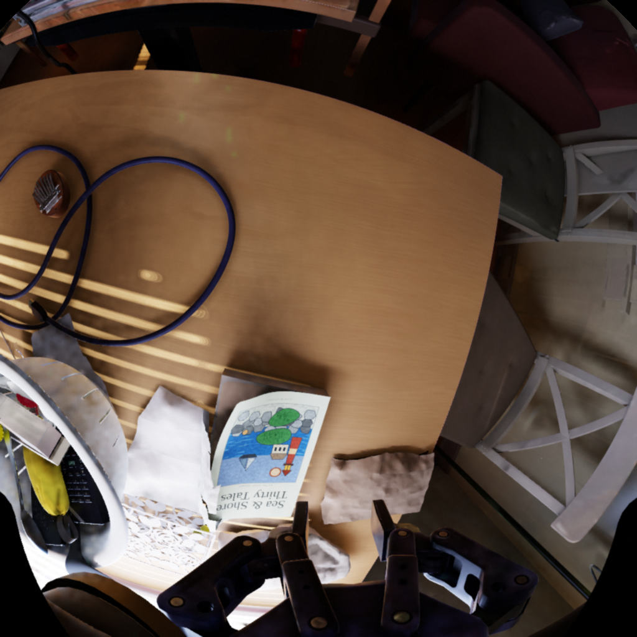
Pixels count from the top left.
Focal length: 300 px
Distance of the crumpled paper at (384, 478) from the lens?
36.7 cm.
Distance of the coiled cable at (223, 196) from the lens?
29.0 cm.
Distance of the white colander bowl at (94, 448) from the lens?
19.3 cm.
Distance of the openwork floral panel at (189, 544) from the lens?
31.8 cm.
Distance of pixel (118, 453) from the lens?
23.3 cm.
Distance of the chair at (512, 156) from the lens?
61.1 cm.
